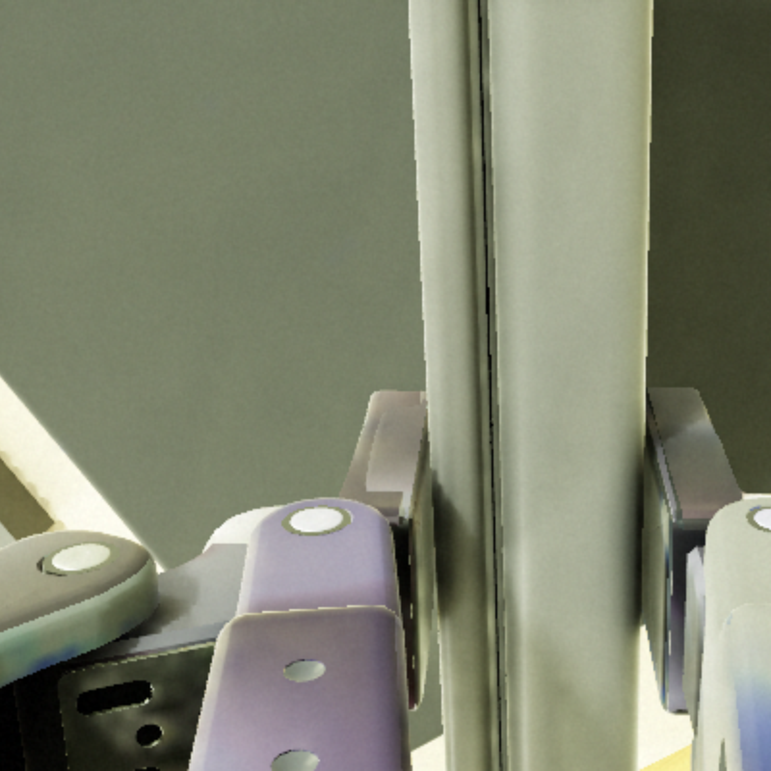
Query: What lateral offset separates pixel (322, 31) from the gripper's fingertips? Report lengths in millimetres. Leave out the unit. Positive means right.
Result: -60
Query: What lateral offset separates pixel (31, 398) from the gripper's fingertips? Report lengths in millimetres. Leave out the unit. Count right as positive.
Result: -168
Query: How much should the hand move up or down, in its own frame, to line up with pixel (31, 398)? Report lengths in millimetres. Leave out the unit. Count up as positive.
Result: -76
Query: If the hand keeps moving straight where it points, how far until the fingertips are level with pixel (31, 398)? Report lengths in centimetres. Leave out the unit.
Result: 24.9
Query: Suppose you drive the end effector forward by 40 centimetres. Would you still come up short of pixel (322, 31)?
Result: Nope
